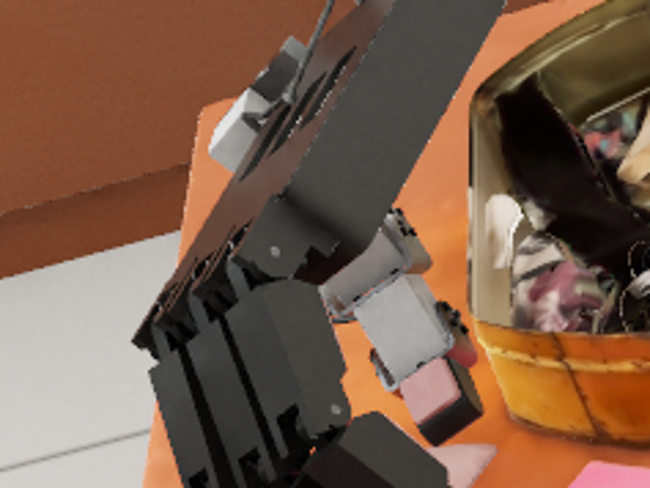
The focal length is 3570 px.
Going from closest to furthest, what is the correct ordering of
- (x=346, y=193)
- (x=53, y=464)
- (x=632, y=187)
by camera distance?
(x=346, y=193) → (x=632, y=187) → (x=53, y=464)

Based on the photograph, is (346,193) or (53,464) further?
(53,464)

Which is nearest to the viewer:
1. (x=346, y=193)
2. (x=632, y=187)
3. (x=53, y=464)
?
(x=346, y=193)

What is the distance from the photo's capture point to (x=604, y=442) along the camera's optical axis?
4.832 feet

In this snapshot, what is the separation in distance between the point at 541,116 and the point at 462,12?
27.1 centimetres

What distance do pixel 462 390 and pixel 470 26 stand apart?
156mm

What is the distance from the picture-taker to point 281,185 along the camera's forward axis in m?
1.281

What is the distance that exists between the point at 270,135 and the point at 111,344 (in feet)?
5.460

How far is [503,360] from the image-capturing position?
58.05 inches

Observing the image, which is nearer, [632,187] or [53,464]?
[632,187]

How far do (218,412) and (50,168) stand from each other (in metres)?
1.778

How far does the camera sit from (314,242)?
127.5 cm

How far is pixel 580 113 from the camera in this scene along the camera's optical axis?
164.0 centimetres

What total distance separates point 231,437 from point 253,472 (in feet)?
0.050

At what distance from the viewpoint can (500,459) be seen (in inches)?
58.60

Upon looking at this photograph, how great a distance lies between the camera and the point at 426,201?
1.647 meters

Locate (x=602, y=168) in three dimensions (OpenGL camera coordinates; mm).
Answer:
(126, 34, -1614)

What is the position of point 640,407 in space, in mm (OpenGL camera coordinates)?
(128, -66, -1449)

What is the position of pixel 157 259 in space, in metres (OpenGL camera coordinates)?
(-0.145, -0.013, -3.105)

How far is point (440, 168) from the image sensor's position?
1664mm

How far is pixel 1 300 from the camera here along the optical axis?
3.141 m

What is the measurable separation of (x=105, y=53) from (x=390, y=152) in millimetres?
1707
